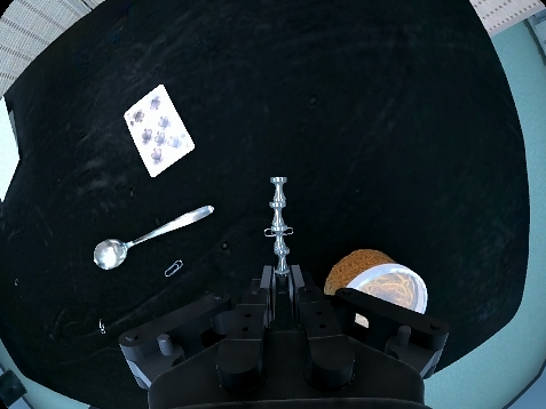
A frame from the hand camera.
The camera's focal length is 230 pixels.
- camera range to the white playing card seen at 163,150: 20.9 centimeters.
- camera range to the silver spoon seen at 107,249: 21.7 centimeters.
- dist the silver spoon seen at 107,249 to the white playing card seen at 163,150: 13.4 centimeters.
- larger camera distance the point at 251,336 or the round container seen at 359,258: The round container seen at 359,258.
- measured depth of the point at 96,359: 24.2 centimeters.
- the point at 395,178 depth from viewpoint: 21.0 centimeters.
- measured distance the point at 251,336 to the round container seen at 359,258: 15.4 centimeters.
- the point at 263,50 camera range: 20.1 centimeters.
